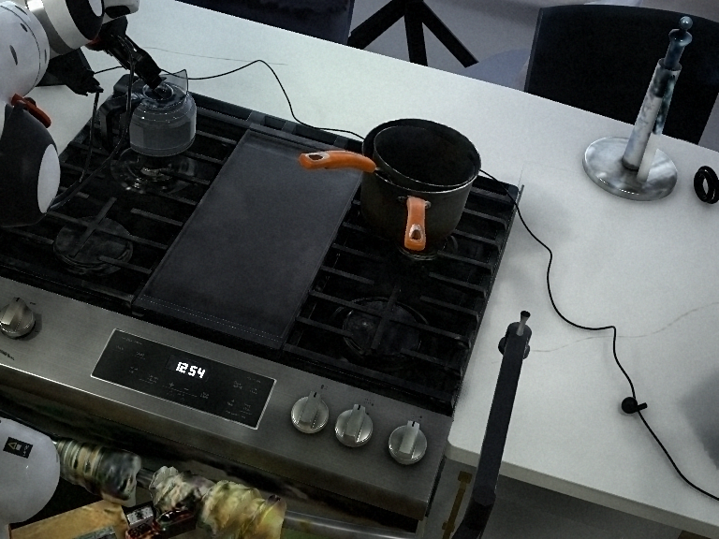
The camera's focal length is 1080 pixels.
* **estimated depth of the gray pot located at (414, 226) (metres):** 1.53
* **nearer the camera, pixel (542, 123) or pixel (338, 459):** pixel (338, 459)
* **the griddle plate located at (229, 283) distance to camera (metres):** 1.65
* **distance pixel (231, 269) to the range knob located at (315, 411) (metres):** 0.30
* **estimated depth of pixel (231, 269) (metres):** 1.67
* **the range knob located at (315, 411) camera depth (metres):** 1.49
